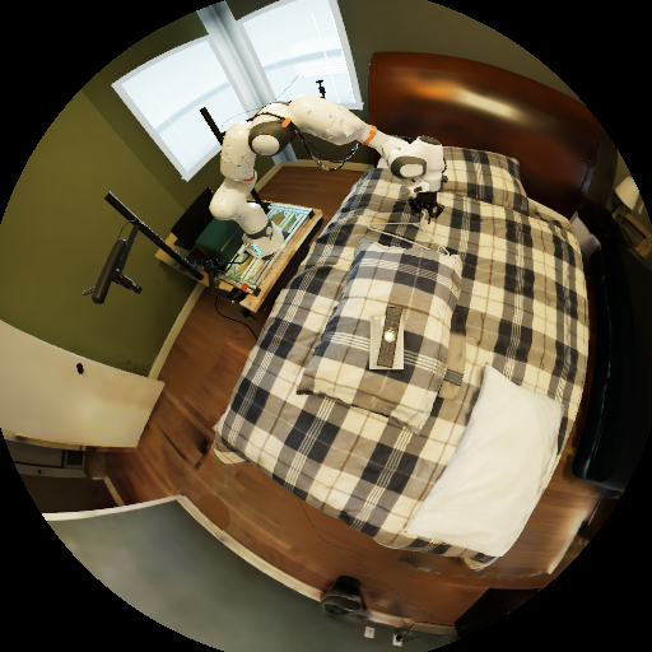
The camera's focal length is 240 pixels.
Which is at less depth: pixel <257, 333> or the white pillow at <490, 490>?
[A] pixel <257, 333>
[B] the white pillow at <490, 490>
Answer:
B
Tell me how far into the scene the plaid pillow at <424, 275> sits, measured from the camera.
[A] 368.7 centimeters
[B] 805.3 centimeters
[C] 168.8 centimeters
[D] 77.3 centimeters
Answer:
D
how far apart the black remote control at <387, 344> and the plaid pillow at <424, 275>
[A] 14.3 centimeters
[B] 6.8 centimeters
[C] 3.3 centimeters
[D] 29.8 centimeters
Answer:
D
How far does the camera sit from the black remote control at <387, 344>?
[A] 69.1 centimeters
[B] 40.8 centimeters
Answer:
A
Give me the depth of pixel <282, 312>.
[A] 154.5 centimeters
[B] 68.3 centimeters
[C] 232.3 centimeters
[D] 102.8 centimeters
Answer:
D
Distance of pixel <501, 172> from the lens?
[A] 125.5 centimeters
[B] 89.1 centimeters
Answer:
B
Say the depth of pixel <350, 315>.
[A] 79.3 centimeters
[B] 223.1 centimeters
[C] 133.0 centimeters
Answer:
A
